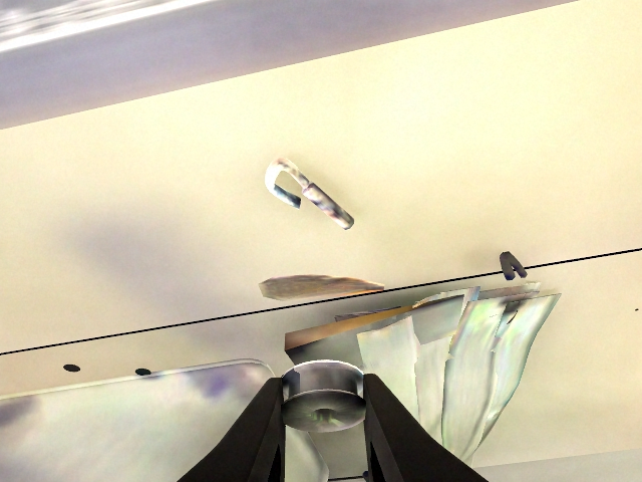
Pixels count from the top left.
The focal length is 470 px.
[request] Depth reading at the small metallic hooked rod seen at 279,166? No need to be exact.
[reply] Somewhere near 10 centimetres.
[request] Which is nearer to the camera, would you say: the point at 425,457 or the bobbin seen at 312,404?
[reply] The closer one is the point at 425,457.
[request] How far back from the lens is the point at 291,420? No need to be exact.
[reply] Roughly 11 centimetres from the viewpoint.
